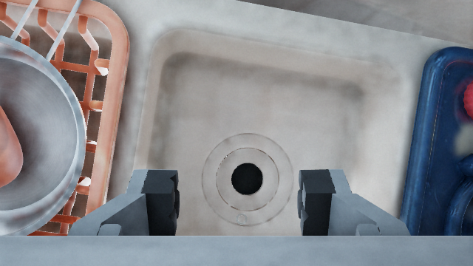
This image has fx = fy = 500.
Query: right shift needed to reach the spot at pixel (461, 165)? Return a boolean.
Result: True
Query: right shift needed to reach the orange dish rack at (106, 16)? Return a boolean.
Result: False
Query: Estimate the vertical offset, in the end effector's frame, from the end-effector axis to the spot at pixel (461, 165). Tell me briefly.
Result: It's 3.2 centimetres down in the gripper's frame.
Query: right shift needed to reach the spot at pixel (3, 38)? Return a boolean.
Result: False
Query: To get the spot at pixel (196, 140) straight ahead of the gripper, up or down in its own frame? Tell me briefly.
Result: Go down.
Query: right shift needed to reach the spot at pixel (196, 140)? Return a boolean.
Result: False
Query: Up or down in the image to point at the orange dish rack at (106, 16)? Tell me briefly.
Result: Up.
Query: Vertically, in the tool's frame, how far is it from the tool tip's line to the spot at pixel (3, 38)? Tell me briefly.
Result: Offset is 3.2 centimetres up.
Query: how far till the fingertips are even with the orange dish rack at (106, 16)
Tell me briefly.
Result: 8.1 centimetres or so.
